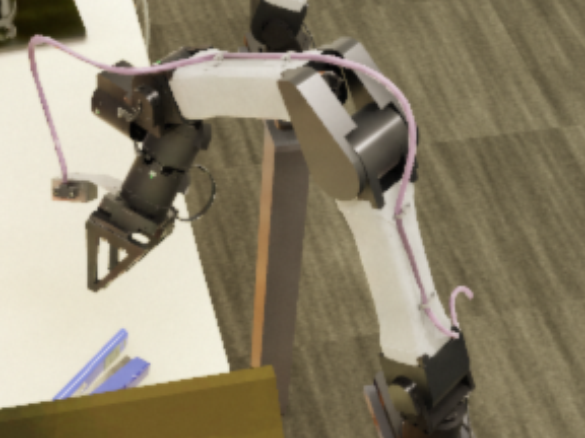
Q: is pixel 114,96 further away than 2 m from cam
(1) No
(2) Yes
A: 1
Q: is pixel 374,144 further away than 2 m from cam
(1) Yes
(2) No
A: 2
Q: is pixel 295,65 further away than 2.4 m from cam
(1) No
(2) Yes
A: 1
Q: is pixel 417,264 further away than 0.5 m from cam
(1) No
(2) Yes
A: 2
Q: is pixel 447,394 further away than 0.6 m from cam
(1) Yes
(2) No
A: 1
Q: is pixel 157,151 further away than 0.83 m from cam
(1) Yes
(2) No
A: 1
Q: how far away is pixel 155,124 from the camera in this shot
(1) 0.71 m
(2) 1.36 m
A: 2
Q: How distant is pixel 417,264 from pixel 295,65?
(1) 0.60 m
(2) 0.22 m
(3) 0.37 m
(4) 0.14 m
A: 2
